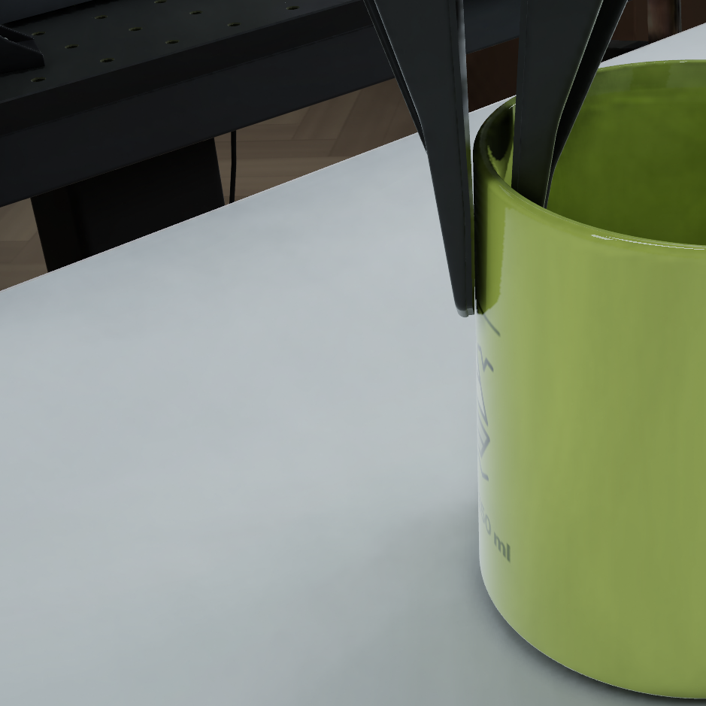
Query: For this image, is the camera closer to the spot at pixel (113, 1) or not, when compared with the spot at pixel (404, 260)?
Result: No
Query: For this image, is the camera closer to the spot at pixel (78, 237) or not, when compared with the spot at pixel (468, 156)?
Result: No
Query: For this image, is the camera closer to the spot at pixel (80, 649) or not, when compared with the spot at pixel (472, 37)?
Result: Yes
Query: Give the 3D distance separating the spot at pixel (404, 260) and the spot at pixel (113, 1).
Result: About 26.0 cm
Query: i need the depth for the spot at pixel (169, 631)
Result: About 29.9 cm
